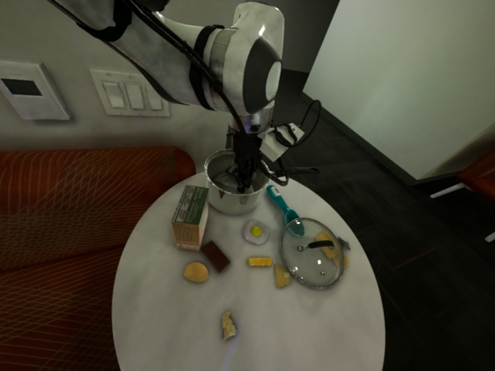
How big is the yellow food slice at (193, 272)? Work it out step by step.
Real size ≈ 5.0 cm
Edge pixels: (183, 272), (208, 272)
Size in pixels = 208 − 183 = 25 px
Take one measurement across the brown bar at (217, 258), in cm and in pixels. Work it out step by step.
Real size ≈ 6.8 cm
Edge pixels: (206, 244), (225, 268)
Size in pixels = √((225 − 206)² + (268 − 244)²) = 31 px
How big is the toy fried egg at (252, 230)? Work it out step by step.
Real size ≈ 6.7 cm
Edge pixels: (244, 226), (267, 238)
Size in pixels = √((267 − 244)² + (238 − 226)²) = 26 px
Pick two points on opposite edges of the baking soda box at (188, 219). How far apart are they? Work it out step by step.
Real size ≈ 14.4 cm
Edge pixels: (182, 248), (196, 186)
Size in pixels = √((196 − 182)² + (248 − 186)²) = 64 px
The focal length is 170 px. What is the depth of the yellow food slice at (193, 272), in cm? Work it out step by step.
Distance from the camera = focal length × real size ÷ size in pixels = 170 × 5.0 ÷ 25 = 34.0 cm
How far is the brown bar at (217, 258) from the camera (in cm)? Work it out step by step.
Distance from the camera = focal length × real size ÷ size in pixels = 170 × 6.8 ÷ 31 = 37.3 cm
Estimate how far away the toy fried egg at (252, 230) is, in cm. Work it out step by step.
Distance from the camera = focal length × real size ÷ size in pixels = 170 × 6.7 ÷ 26 = 43.8 cm
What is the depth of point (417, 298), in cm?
117.4
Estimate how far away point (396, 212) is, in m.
1.742
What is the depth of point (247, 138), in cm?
21.1
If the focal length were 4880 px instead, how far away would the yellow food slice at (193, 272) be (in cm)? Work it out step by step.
Distance from the camera = focal length × real size ÷ size in pixels = 4880 × 5.0 ÷ 25 = 976.0 cm
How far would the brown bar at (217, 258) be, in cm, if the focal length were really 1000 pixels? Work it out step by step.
Distance from the camera = focal length × real size ÷ size in pixels = 1000 × 6.8 ÷ 31 = 219.4 cm
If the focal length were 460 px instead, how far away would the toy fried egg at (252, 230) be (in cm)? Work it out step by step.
Distance from the camera = focal length × real size ÷ size in pixels = 460 × 6.7 ÷ 26 = 118.5 cm
